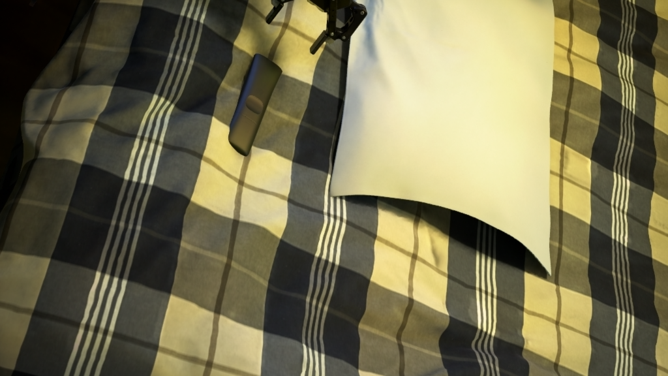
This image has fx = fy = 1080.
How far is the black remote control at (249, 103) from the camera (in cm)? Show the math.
Actual size ≈ 4.6 cm
Endpoints: (238, 99), (265, 110)
Apparent size = √((265 - 238)² + (110 - 99)²) = 29 px
Distance from the camera = focal length · actual size / apparent size = 1080 · 4.6 / 29 = 171.3 cm
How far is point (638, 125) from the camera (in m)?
2.194
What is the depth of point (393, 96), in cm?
174.1
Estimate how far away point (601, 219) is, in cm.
203.0
